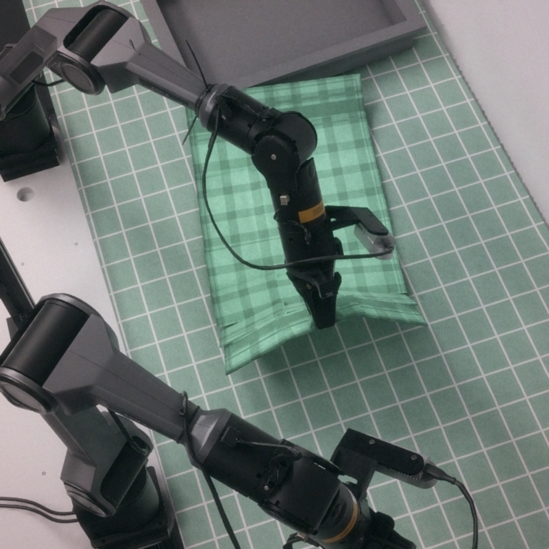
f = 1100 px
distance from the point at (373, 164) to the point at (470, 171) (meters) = 0.14
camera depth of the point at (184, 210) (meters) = 1.57
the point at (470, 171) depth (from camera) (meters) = 1.57
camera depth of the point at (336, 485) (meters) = 0.94
